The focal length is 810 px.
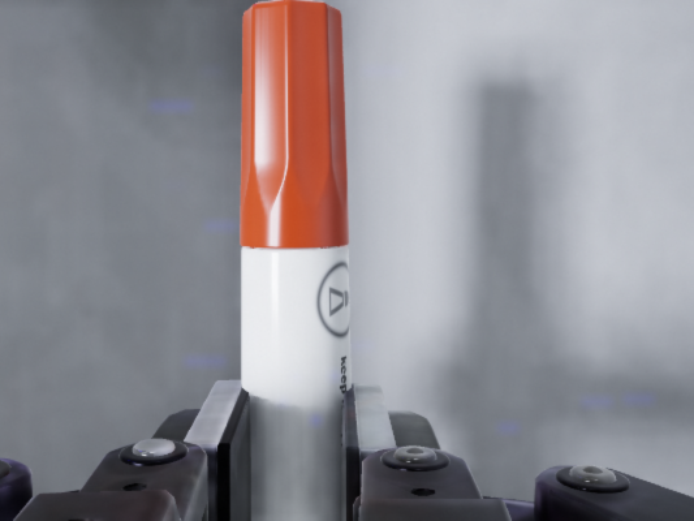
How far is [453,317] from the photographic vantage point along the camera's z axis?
0.598 feet

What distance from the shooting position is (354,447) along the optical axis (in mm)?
101

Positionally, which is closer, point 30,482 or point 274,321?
point 30,482

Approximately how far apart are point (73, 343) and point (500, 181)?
4.03 inches

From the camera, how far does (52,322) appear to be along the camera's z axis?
0.182 meters

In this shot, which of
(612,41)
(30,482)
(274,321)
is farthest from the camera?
(612,41)

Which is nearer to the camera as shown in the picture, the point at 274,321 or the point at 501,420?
the point at 274,321

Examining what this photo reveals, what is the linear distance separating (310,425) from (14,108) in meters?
0.105

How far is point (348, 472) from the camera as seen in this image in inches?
3.95

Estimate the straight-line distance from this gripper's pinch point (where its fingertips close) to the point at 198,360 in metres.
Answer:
0.053

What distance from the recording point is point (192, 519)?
0.080 metres

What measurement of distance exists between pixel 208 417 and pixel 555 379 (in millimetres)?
97

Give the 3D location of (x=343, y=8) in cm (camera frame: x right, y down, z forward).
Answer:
(-0.1, -5.5, 17.6)

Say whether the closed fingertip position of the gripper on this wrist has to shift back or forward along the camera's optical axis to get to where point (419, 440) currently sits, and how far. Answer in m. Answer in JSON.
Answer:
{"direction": "back", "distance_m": 0.021}

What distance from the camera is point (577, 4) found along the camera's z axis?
0.176 meters

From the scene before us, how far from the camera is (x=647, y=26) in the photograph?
0.580 ft

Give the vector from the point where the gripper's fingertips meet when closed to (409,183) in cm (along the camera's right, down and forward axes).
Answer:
(2.2, -4.8, 4.2)

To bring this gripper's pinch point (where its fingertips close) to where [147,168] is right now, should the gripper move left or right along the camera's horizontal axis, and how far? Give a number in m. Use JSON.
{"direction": "left", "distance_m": 0.036}

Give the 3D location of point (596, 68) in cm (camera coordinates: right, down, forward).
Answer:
(5.4, -4.2, 17.7)

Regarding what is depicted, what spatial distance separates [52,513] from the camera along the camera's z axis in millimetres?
64

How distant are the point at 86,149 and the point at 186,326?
0.045 meters

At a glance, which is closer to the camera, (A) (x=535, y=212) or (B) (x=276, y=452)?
(B) (x=276, y=452)

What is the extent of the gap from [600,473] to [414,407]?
0.327 feet

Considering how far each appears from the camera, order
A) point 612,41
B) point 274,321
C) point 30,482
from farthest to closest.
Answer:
point 612,41, point 274,321, point 30,482

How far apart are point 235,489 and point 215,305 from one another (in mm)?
80

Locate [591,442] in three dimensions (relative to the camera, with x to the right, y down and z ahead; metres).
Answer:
(0.055, 0.041, 0.185)

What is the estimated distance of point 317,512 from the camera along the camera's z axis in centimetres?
12.4
